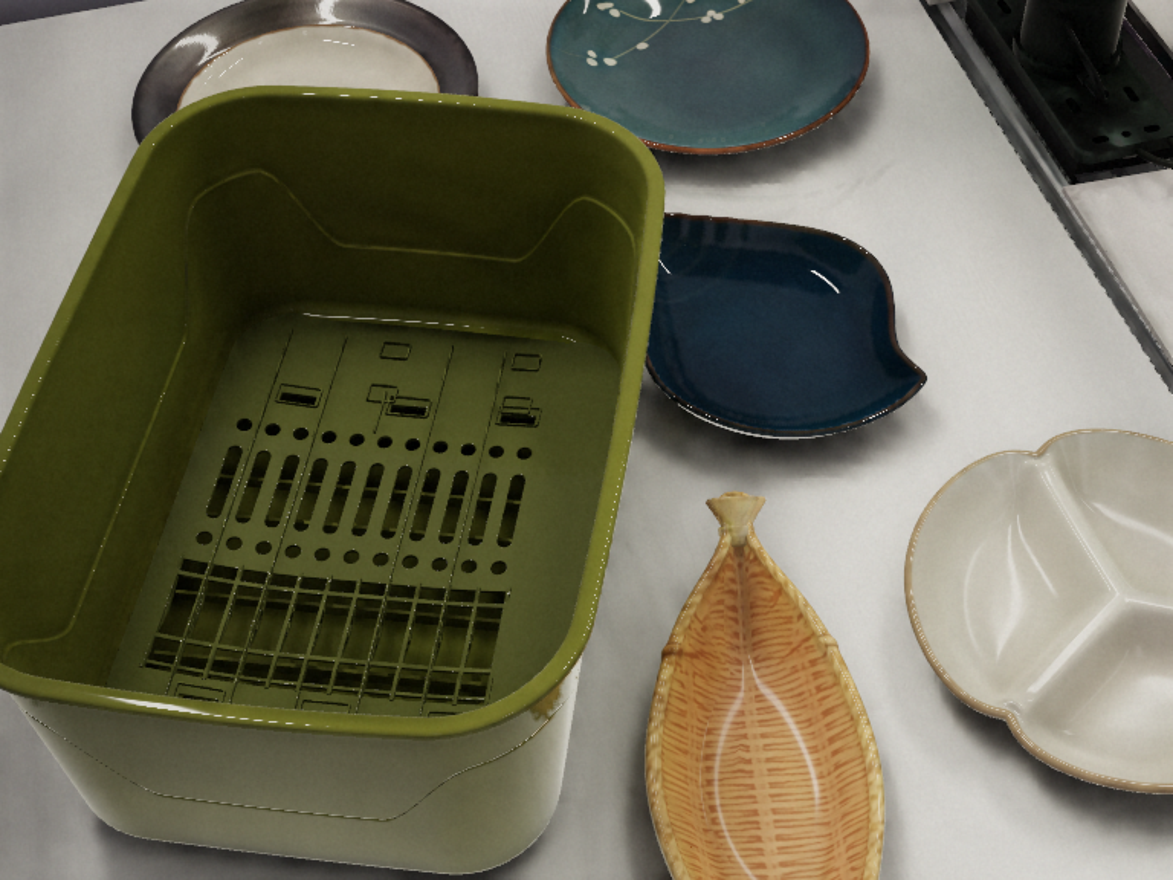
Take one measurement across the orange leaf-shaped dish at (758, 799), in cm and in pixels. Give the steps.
Physical span ≈ 9.7 cm
Edges: (655, 685), (854, 685)
Span in pixels = 854 - 655 = 199 px
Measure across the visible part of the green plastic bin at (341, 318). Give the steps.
Physical span ≈ 40.2 cm
Edges: (264, 853), (363, 88)
Span in pixels = √((363 - 264)² + (853 - 88)²) = 771 px
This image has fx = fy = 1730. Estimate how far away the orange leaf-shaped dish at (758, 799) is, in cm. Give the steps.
Depth = focal length × physical span / span in pixels = 1730 × 9.7 / 199 = 84.3 cm
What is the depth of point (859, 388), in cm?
99.0
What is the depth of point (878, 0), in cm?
123.9
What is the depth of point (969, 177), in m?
1.12
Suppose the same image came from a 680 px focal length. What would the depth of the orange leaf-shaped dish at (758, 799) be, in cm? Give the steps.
Depth = focal length × physical span / span in pixels = 680 × 9.7 / 199 = 33.1 cm
